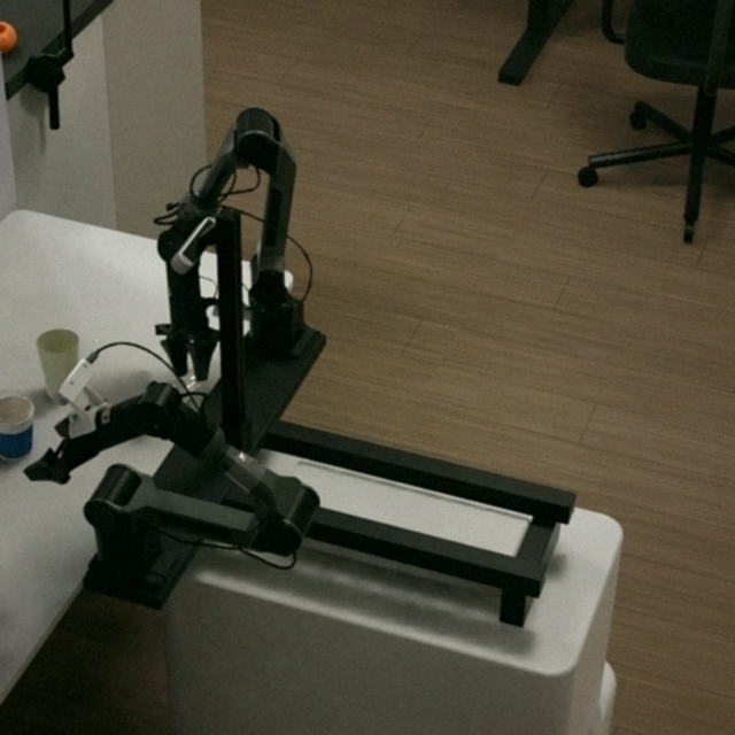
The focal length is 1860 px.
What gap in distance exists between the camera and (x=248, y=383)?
3.246 metres

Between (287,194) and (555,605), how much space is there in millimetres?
819

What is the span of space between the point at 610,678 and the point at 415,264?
1.756 m

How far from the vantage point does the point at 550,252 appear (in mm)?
4983

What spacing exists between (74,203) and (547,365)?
127.5 cm

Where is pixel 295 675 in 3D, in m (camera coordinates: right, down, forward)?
(-0.119, 0.509, 3.073)

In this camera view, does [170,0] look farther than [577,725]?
Yes

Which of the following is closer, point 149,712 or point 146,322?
point 146,322

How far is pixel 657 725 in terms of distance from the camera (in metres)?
3.685

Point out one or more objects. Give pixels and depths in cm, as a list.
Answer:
- blue sleeved cup [9,451]: 311.4 cm

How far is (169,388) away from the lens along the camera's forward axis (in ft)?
8.728

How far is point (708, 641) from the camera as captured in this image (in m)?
3.868

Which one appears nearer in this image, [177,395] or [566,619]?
[177,395]

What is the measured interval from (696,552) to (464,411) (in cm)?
68.2

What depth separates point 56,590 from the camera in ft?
9.495

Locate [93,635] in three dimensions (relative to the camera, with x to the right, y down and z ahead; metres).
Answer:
(-0.566, 0.554, 3.845)

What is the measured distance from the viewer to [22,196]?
3762 millimetres

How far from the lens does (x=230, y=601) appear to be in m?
3.020
